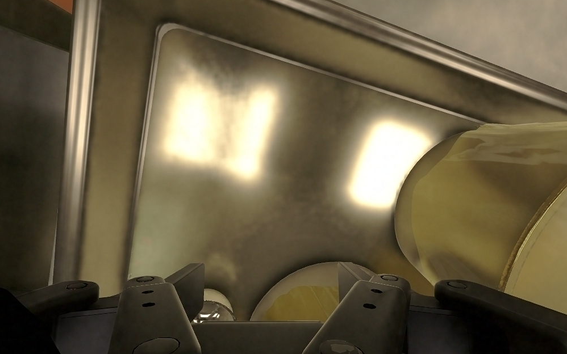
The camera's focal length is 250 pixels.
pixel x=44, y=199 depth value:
45.6 centimeters
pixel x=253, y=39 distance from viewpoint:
19.2 centimeters
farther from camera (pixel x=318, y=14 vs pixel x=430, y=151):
Pixel x=430, y=151
